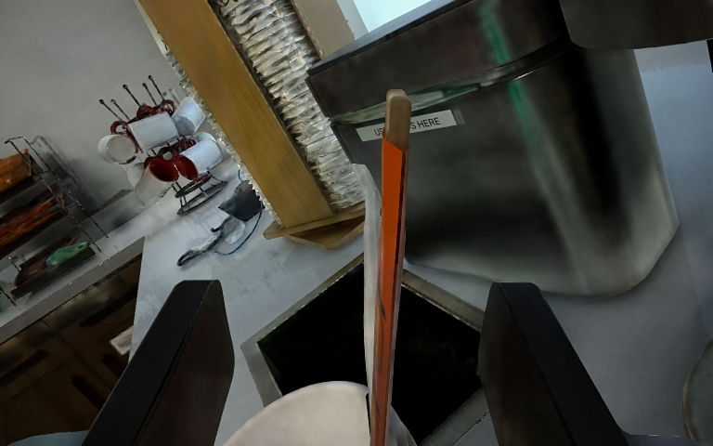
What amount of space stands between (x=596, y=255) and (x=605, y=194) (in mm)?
43

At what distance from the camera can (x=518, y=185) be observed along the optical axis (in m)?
0.286

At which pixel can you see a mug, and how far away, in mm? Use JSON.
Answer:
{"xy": [149, 192], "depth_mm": 1287}

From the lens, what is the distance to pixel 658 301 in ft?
0.920

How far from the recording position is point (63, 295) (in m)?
1.387

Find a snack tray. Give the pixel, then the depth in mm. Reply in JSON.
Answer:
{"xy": [31, 287], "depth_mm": 1541}

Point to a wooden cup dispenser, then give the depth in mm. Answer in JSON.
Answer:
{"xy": [297, 201], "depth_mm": 614}

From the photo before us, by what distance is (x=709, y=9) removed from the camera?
0.238ft

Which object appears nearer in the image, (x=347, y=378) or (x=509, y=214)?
(x=509, y=214)

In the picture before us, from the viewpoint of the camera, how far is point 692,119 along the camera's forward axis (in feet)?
1.429

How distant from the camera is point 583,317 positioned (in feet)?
0.981

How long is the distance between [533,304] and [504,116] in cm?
21.7

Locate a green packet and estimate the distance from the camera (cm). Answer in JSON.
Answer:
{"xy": [60, 254], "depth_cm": 157.3}

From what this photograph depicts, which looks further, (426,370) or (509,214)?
(426,370)

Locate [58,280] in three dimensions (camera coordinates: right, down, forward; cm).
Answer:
(-105.3, 20.1, 155.8)

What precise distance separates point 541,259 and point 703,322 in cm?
9.6

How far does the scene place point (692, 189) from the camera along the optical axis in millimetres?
352

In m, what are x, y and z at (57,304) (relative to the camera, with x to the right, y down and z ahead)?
(-0.938, 0.255, 1.384)

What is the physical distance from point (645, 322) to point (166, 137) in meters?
1.273

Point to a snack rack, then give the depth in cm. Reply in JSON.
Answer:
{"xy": [18, 170], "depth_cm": 152.0}

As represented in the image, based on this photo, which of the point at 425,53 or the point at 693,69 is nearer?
the point at 425,53

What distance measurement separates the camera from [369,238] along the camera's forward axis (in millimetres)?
133
